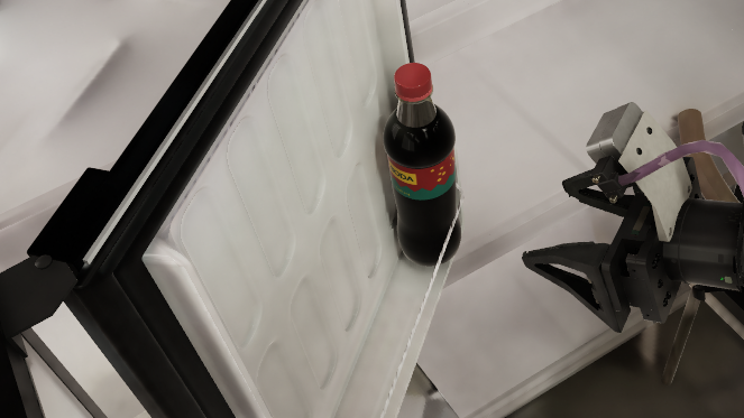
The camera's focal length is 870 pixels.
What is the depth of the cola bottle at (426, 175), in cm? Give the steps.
Actual span ~ 5.9 cm
Edge pixels: (391, 181), (455, 171)
Span in pixels = sqrt((455 - 391)**2 + (181 - 171)**2) = 65 px
Distance = focal length * actual span / span in pixels = 870 * 5.9 / 65 = 79.0 cm
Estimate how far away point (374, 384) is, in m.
0.811
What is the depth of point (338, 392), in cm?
80.0
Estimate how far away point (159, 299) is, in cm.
47.9
